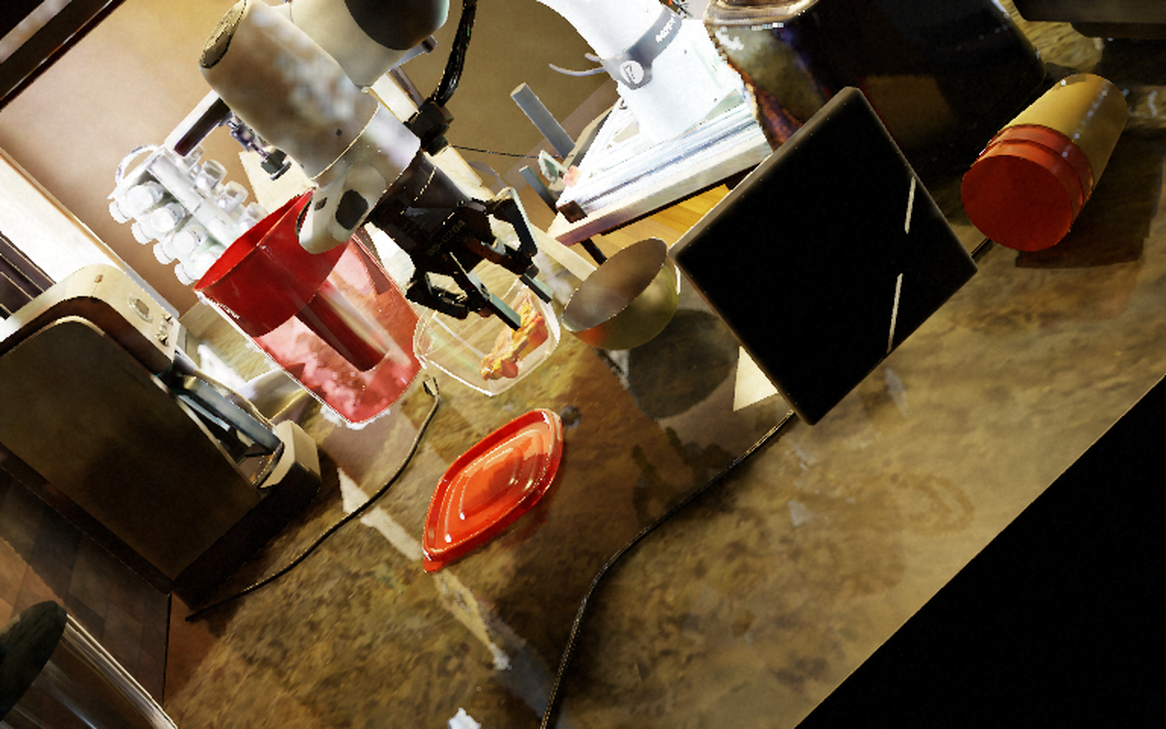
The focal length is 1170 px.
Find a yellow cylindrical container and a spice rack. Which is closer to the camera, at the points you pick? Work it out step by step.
Yellow cylindrical container: pixel (1096, 114), depth ≈ 78.9 cm
Spice rack: pixel (170, 204), depth ≈ 225.2 cm
Compare the depths: 78.9 < 225.2
Answer: yellow cylindrical container
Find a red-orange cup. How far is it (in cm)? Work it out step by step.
Position in the image: (1013, 192)
Edges: (983, 156), (1064, 237)
Span in pixels = √((1064 - 983)² + (237 - 156)²) = 115 px
True span ≈ 7.8 cm
Distance = focal length · true span / span in pixels = 1170 · 7.8 / 115 = 79.4 cm
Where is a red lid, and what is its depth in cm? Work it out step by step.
Position in the image: (460, 515)
Edges: (423, 536), (561, 433)
Span in pixels = √((561 - 423)² + (536 - 433)²) = 172 px
True span ≈ 16.2 cm
Distance = focal length · true span / span in pixels = 1170 · 16.2 / 172 = 110.2 cm
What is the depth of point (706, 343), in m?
1.012
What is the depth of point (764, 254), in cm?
54.7
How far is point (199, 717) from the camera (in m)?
1.136
